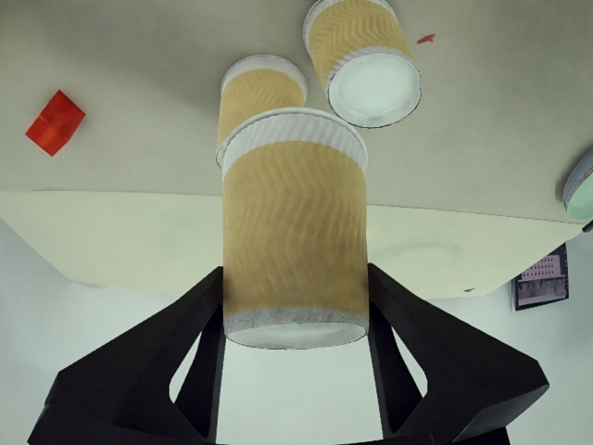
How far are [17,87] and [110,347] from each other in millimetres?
312

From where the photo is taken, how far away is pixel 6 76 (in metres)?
0.17

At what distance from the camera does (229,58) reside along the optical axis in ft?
0.67

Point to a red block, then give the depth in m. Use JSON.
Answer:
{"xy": [45, 126], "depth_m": 0.191}

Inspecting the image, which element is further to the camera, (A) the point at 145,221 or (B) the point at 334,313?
(A) the point at 145,221

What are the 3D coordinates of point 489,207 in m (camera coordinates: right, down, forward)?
(0.281, -0.022, 0.378)

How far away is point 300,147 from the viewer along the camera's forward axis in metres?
0.11

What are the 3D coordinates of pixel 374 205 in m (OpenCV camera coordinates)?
(0.099, -0.022, 0.372)

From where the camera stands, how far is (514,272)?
0.62 m

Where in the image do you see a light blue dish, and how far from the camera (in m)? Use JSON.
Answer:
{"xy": [579, 168], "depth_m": 0.275}

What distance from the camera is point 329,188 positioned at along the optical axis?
0.10 metres

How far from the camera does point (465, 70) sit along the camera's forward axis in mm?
205

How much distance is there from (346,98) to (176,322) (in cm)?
13.8

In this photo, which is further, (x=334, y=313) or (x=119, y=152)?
(x=119, y=152)

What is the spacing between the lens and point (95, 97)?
21.7 cm

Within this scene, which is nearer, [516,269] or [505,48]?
[505,48]

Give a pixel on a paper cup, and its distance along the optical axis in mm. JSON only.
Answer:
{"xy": [359, 73], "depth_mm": 139}

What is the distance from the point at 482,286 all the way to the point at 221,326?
796 mm

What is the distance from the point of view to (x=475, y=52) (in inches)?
7.43

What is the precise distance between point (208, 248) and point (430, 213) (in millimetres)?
337
